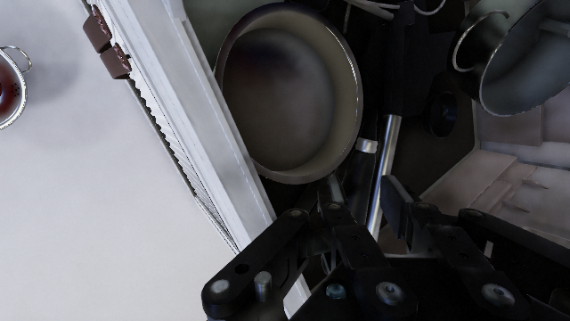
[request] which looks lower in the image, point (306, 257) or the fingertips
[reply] point (306, 257)
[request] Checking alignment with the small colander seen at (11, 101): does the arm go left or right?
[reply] left
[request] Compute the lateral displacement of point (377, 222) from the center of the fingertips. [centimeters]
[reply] right: 1.8 centimeters
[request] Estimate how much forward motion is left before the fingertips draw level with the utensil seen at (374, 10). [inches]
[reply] 1.7 inches
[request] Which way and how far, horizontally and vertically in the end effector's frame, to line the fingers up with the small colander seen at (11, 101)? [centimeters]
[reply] left: 33.8 centimeters, then up: 4.2 centimeters
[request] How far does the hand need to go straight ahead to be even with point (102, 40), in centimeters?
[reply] 5.7 centimeters
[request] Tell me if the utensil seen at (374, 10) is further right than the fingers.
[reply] yes
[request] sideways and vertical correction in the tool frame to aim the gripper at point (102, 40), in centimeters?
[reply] left: 18.5 centimeters, then up: 9.3 centimeters
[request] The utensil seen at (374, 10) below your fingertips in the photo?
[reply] no
